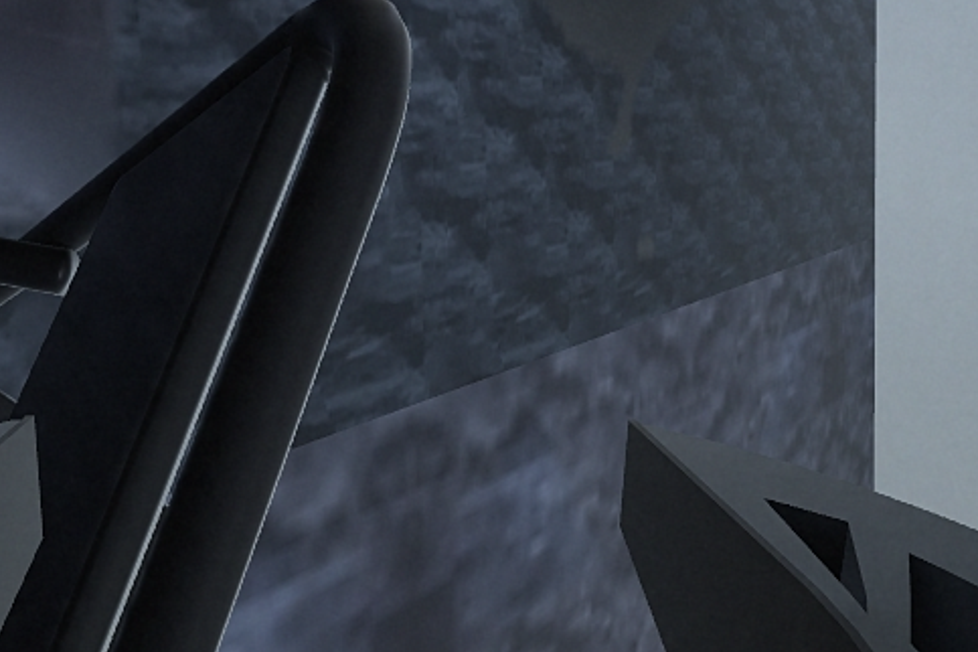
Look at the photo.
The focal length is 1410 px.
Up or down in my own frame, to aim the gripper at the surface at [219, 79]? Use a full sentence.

In the gripper's frame, the vertical direction toward the surface at [219, 79] is down.

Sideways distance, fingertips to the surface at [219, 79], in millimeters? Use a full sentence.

Taken left-right from the claw, the surface at [219, 79] is located 29mm left.

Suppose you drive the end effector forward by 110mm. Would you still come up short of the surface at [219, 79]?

Yes.

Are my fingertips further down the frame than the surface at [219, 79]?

Yes.

